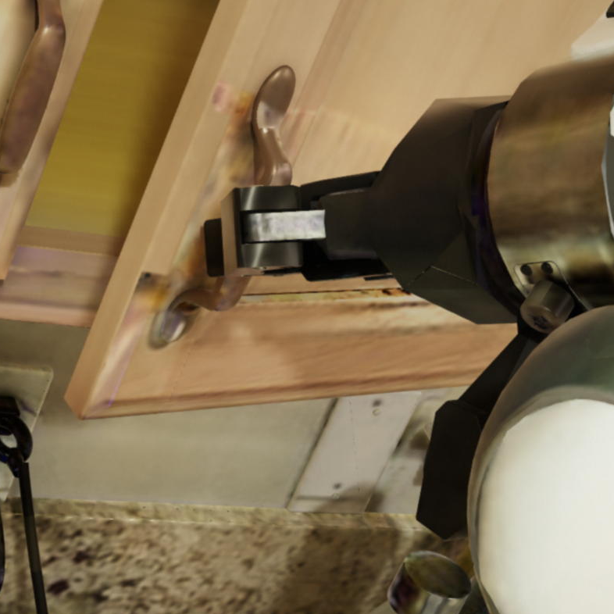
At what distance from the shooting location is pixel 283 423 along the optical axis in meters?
1.40

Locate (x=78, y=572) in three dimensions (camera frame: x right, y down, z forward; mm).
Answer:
(-168, 195, 1391)

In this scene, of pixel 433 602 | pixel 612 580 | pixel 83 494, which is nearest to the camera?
pixel 612 580

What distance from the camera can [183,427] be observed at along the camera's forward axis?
1.37 m

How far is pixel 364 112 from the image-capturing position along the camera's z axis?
0.76 m

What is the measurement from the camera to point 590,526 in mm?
421

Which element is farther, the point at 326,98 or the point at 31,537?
the point at 31,537

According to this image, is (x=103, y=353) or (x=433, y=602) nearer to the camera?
(x=103, y=353)

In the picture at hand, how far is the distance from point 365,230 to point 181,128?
124mm

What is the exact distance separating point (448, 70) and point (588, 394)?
1.174ft

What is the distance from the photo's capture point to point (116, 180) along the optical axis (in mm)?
922

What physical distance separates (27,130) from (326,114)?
4.65 inches

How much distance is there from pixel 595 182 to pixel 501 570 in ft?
0.43

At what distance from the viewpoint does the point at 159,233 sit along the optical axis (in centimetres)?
72.6

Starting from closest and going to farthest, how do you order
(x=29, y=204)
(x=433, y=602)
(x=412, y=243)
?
(x=412, y=243)
(x=29, y=204)
(x=433, y=602)

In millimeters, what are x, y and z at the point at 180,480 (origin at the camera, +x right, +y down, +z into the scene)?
(-93, 128, 1400)

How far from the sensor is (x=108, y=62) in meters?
1.02

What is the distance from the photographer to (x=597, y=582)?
421mm

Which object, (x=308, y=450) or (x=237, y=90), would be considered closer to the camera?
(x=237, y=90)

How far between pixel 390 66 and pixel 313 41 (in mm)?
55

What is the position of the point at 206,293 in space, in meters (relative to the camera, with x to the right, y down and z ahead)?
(-0.039, -0.005, 0.738)

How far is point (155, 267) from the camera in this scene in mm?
735
